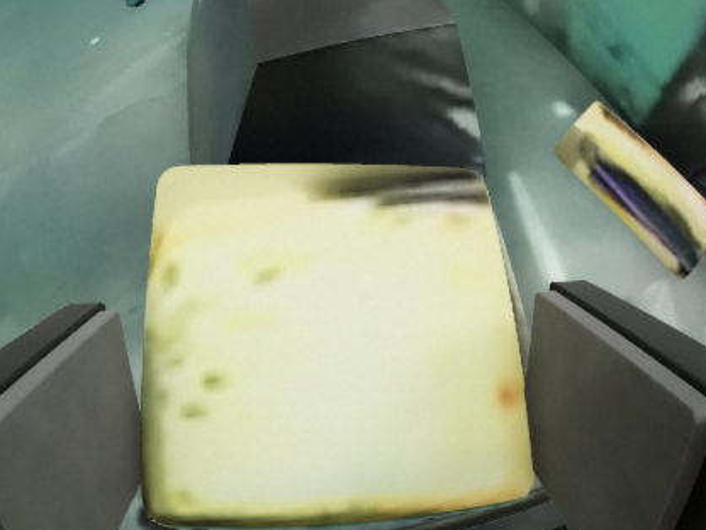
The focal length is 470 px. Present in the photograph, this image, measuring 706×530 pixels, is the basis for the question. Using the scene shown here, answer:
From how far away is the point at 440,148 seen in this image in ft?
0.398

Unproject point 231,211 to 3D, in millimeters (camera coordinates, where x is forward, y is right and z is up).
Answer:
(79, -21, 9)

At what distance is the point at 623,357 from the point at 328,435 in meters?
0.042

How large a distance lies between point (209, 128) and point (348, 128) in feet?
0.140

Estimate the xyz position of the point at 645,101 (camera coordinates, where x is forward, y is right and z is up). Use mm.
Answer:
(153, 115, 63)

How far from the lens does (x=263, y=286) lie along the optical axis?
0.243 ft

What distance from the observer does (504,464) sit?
0.211 ft

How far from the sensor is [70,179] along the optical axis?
0.148 m

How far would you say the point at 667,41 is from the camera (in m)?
0.130

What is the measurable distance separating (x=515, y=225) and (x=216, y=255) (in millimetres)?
104

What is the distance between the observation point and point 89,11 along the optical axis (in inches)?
7.28

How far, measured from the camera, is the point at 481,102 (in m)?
0.166

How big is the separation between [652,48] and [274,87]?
0.461 ft

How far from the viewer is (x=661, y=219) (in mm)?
139

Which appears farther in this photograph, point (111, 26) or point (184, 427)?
point (111, 26)

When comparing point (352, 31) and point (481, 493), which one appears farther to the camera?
point (352, 31)

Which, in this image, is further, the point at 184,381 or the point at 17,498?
the point at 184,381
